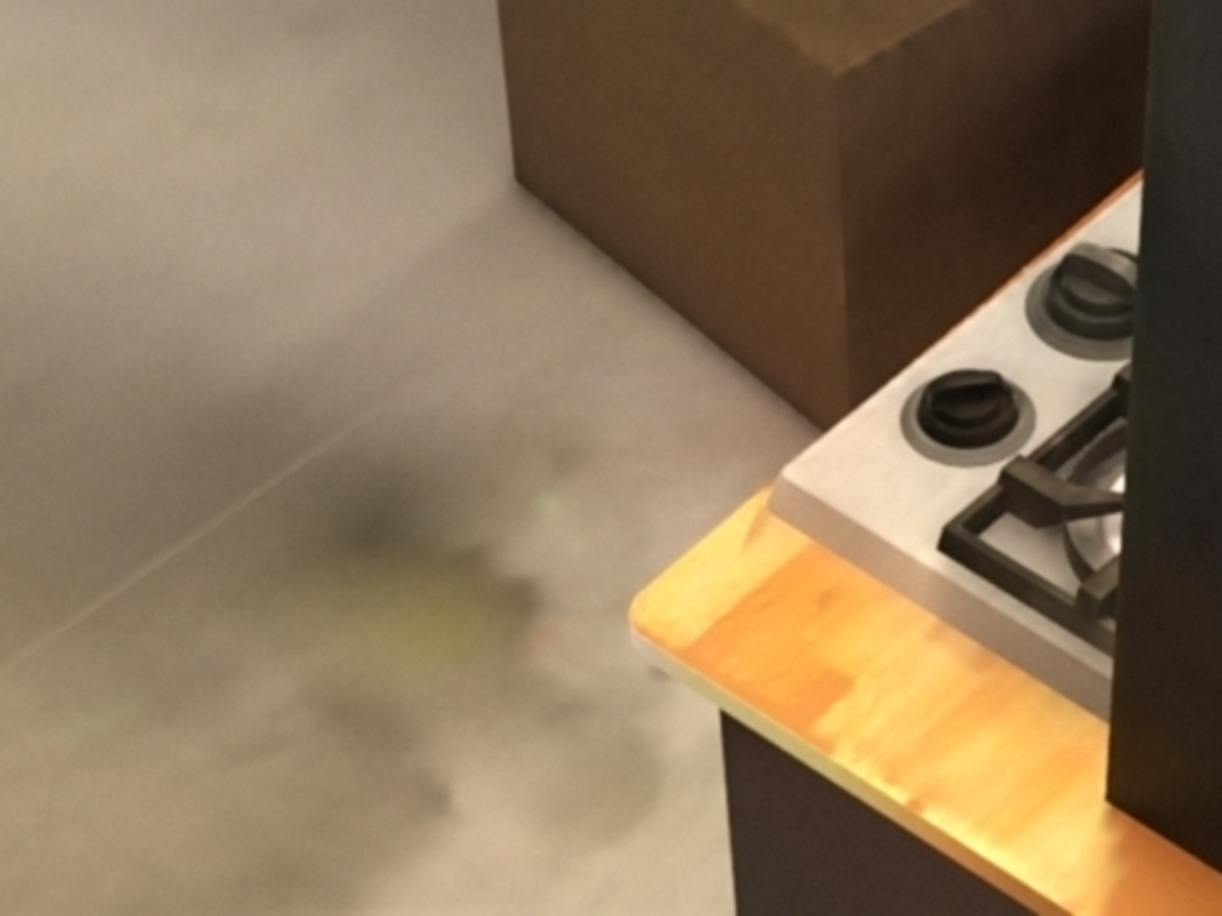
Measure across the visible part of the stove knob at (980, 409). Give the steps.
Physical size ≈ 3.8 cm
Endpoints: (916, 409), (1019, 409)
Size in the image = 1019 - 916 = 103 px
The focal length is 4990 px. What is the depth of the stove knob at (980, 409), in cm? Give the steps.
Depth = focal length * physical size / size in the image = 4990 * 3.8 / 103 = 184.1 cm
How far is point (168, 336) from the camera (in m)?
2.739
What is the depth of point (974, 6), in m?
2.531
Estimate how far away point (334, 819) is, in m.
2.477
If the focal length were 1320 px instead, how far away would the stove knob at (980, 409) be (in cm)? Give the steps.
Depth = focal length * physical size / size in the image = 1320 * 3.8 / 103 = 48.7 cm
